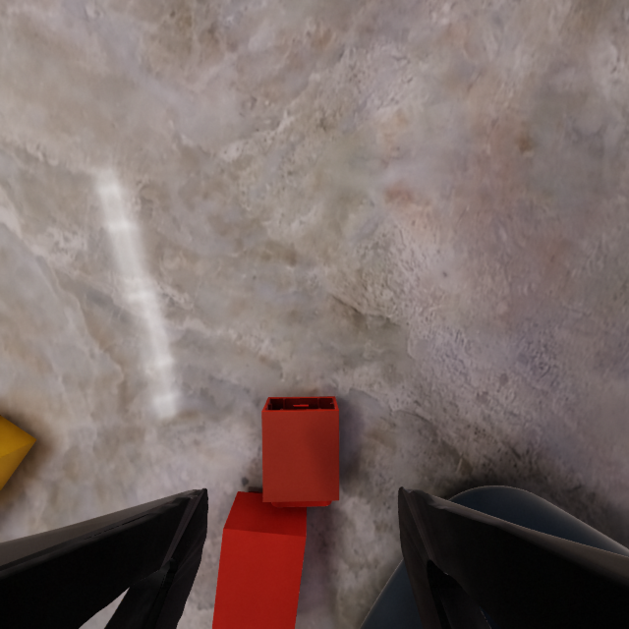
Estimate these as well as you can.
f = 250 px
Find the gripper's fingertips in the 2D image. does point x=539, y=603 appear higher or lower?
lower
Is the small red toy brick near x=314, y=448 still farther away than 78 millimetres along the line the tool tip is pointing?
no
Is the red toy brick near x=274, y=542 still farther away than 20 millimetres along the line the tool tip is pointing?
yes
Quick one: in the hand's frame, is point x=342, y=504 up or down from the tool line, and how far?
35 millimetres down
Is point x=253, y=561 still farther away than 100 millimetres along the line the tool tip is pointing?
no
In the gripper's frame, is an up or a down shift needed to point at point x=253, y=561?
down
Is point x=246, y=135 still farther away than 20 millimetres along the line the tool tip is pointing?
yes
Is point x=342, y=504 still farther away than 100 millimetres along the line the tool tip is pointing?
no
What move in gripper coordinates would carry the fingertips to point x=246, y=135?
29 millimetres left, 137 millimetres up, 39 millimetres forward
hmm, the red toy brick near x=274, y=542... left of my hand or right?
left
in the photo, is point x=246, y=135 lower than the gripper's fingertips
no
